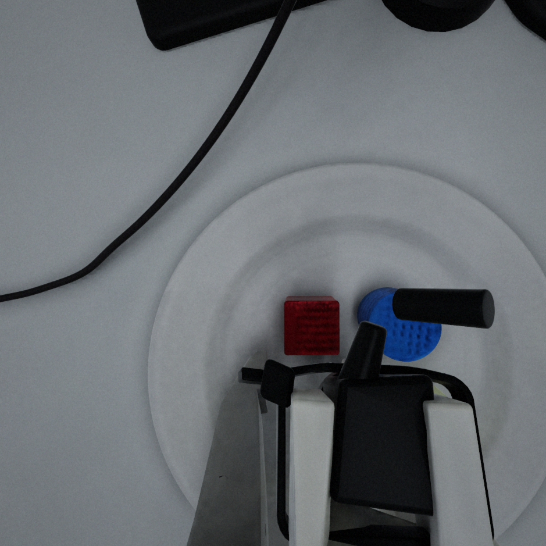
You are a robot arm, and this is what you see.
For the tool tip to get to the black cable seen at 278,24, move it 1 cm to the left, 10 cm up and 3 cm forward.
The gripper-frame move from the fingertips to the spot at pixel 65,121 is 11 cm to the left, 8 cm up and 7 cm forward.
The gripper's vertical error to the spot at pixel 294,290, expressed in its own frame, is 1 cm up.
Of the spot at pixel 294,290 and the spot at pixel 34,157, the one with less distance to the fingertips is the spot at pixel 294,290.
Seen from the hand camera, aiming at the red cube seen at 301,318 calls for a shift up.
